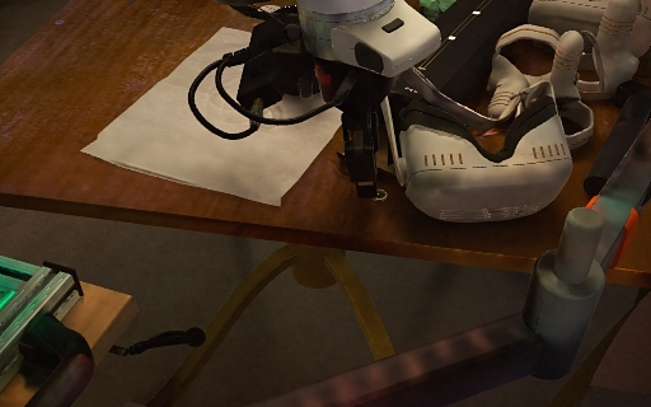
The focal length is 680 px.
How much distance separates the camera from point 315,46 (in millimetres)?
613

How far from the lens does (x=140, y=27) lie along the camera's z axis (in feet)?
3.604

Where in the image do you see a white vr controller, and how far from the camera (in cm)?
[572, 45], 78.0 cm

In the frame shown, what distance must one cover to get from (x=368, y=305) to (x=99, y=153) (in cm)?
67.8

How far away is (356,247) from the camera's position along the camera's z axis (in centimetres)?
73.4

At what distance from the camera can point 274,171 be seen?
2.652 ft

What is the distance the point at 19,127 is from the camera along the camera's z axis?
2.927 feet

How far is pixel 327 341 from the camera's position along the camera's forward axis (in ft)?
5.240

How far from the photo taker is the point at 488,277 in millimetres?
1739

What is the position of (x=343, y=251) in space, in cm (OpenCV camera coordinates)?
(3.9, 10.0, 143.6)

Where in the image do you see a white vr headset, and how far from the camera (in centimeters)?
(455,169), 67.0 centimeters

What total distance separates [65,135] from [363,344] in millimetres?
924

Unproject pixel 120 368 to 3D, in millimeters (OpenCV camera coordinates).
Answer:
(-466, 374, 1554)

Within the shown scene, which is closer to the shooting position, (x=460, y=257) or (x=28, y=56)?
(x=460, y=257)

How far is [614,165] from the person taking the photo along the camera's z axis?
756 millimetres

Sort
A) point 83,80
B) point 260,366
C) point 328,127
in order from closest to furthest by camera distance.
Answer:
point 328,127
point 83,80
point 260,366

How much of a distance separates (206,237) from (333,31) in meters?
1.356

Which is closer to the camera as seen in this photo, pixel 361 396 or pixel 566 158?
pixel 361 396

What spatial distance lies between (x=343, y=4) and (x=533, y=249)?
0.319 meters
